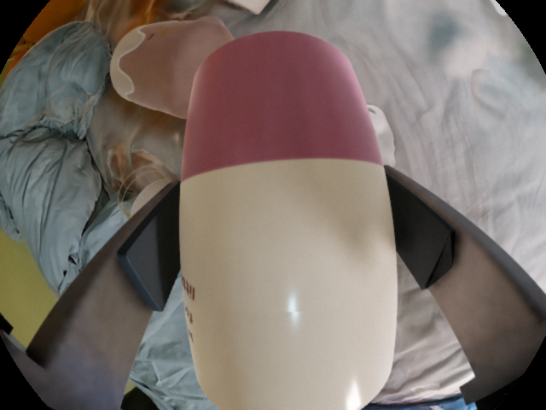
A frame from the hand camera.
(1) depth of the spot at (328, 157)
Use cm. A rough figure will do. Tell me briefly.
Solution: From the lens, the spot at (328, 157) is about 4 cm away.
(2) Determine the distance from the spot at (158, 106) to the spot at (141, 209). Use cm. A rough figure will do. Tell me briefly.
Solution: Taking depth into account, the spot at (158, 106) and the spot at (141, 209) are 12 cm apart.
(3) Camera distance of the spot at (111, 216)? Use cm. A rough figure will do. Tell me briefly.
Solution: From where the picture was taken, the spot at (111, 216) is about 27 cm away.
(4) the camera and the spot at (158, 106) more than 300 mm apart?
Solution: no
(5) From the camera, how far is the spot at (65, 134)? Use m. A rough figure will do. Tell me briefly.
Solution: From the lens, the spot at (65, 134) is about 0.31 m away.
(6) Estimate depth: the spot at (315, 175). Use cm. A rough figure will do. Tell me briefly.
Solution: From the lens, the spot at (315, 175) is about 4 cm away.
